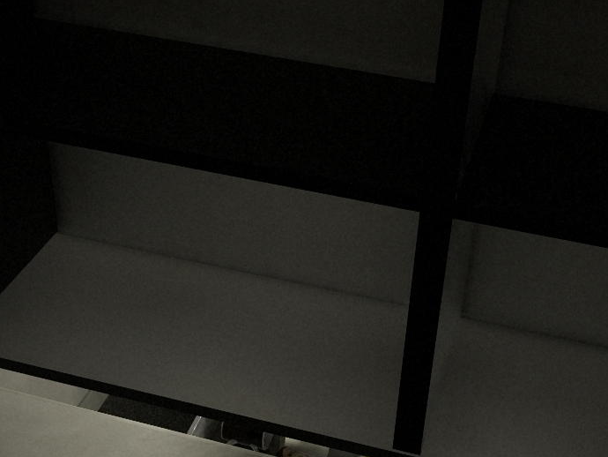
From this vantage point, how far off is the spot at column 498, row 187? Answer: 1.03 m.
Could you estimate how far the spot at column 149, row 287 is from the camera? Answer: 1.44 m.
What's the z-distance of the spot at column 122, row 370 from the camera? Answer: 1.30 m.
